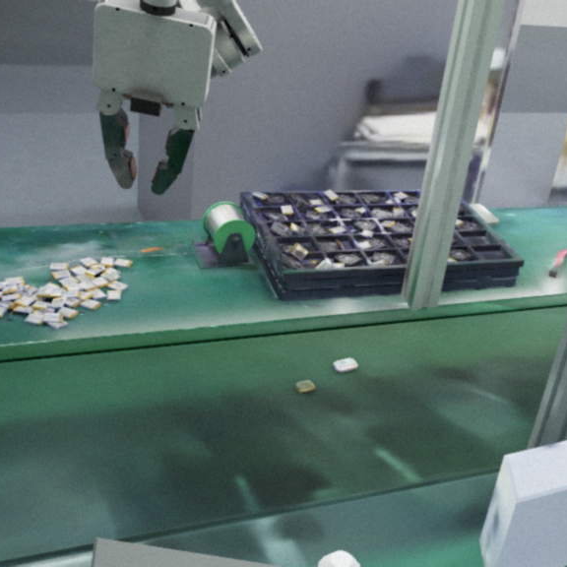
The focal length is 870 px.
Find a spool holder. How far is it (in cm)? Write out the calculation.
Position in the image: (229, 243)
Opposite edges: (218, 202), (223, 267)
Apparent size = √((223 - 218)² + (267 - 202)²) = 65 px
True size ≈ 11.2 cm
Depth = focal length · true size / apparent size = 870 · 11.2 / 65 = 149.9 cm
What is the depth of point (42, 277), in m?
1.33
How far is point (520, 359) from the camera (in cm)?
136.0
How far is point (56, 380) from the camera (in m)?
1.13
